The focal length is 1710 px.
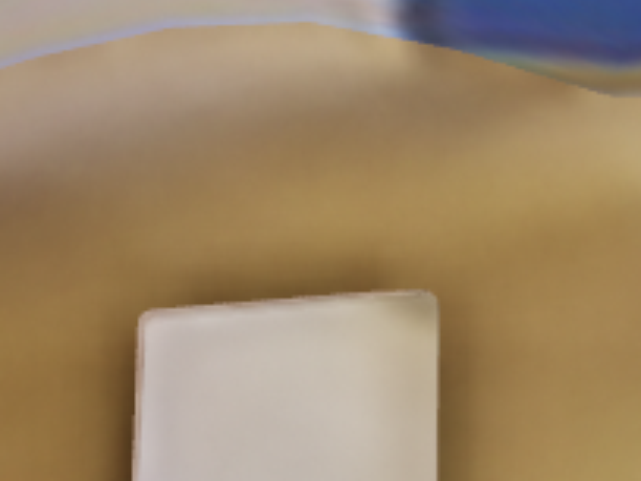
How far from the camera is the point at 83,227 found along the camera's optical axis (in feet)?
0.503

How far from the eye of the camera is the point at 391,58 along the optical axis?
15.6 cm

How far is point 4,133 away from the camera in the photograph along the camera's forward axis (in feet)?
0.511

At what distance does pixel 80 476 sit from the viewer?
14.8 centimetres

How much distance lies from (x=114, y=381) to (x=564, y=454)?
0.040 m

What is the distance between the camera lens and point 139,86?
0.513 feet

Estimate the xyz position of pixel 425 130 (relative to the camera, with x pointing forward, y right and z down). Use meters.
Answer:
(0.154, 0.010, -0.010)

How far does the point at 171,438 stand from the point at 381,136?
35 mm

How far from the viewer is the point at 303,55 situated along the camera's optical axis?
0.156m

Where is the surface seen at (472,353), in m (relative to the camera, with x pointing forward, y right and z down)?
(0.149, 0.013, 0.010)

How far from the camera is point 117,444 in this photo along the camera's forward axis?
148mm

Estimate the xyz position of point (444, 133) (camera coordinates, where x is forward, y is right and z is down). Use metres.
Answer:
(0.154, 0.011, -0.010)

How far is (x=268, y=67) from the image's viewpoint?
15.6 centimetres

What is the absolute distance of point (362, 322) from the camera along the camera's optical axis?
0.140 meters
